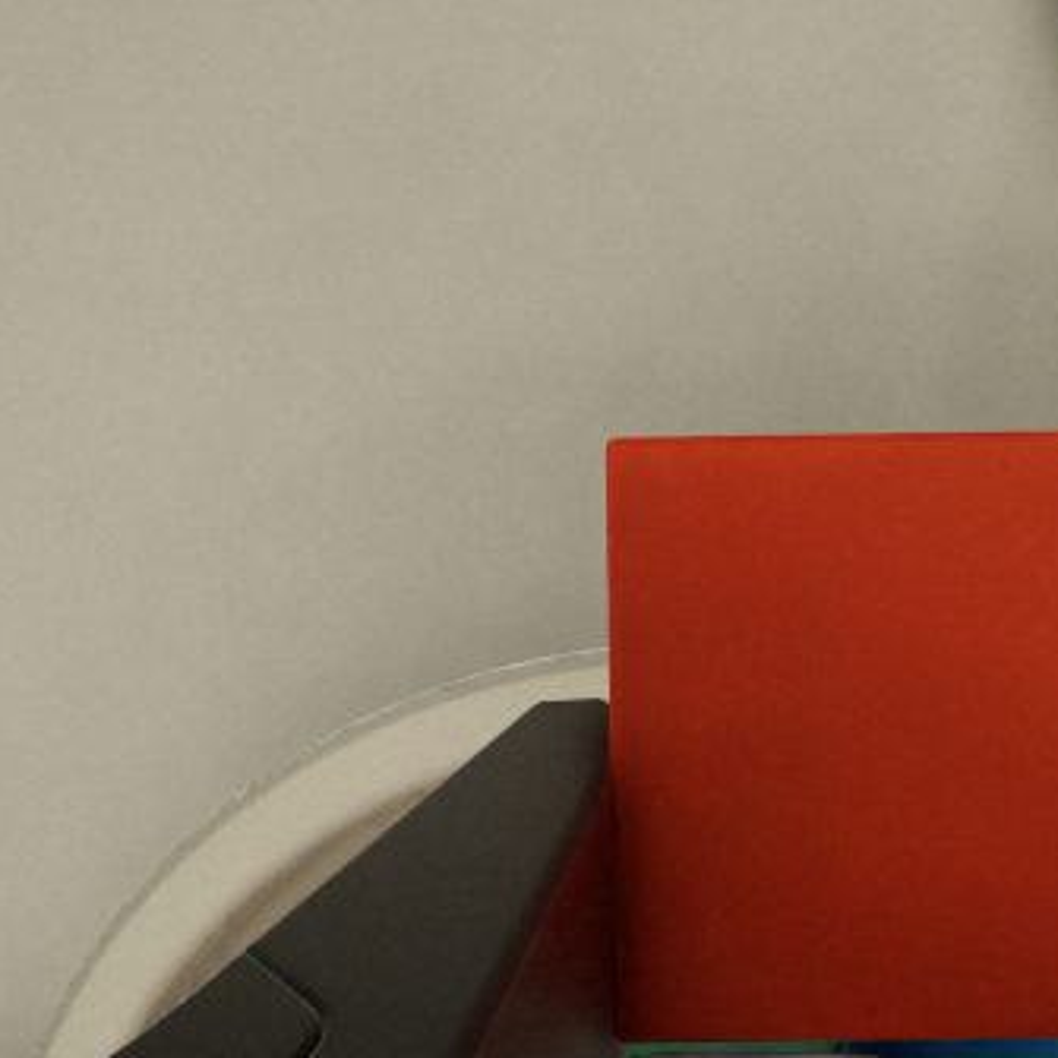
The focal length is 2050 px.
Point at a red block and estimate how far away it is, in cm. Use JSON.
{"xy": [1002, 620], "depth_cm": 9.8}
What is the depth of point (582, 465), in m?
0.248
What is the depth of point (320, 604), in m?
0.256
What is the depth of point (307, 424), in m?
0.251
